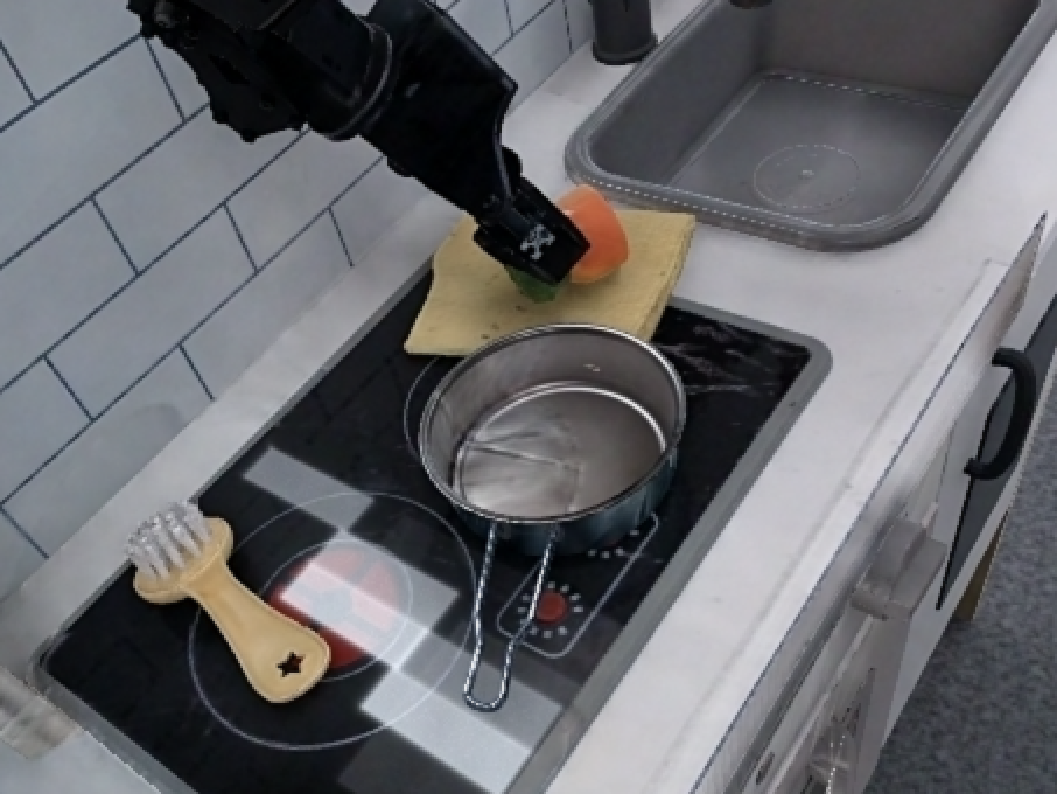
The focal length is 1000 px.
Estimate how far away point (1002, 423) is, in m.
0.568
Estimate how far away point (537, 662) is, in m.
0.335
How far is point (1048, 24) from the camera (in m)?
0.491
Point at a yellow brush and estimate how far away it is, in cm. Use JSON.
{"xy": [248, 620], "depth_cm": 36.5}
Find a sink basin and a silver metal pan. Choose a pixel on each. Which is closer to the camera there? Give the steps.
Sink basin: pixel (815, 96), depth ≈ 61.1 cm
Silver metal pan: pixel (591, 472), depth ≈ 37.8 cm
Comparison: 37.8 < 61.1
Closer: silver metal pan
